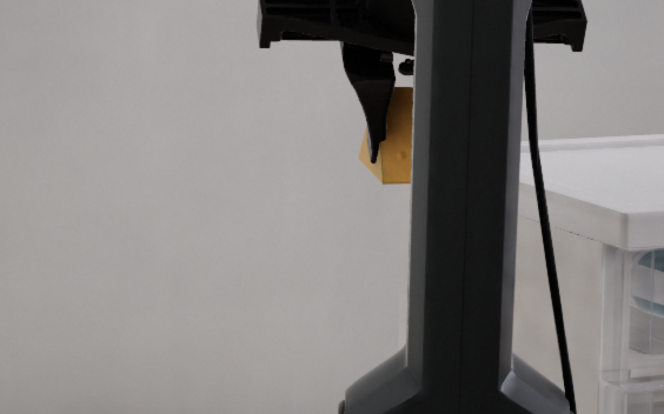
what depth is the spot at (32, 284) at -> Roughly 1.89 m.
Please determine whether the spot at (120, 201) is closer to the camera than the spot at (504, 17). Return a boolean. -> false
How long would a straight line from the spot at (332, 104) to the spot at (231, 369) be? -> ~0.18 m
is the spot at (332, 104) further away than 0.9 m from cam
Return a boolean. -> true
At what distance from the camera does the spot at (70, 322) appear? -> It's about 1.89 m away.
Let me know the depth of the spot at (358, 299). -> 1.92 m, roughly.
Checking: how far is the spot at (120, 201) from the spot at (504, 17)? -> About 0.82 m, straight-line.
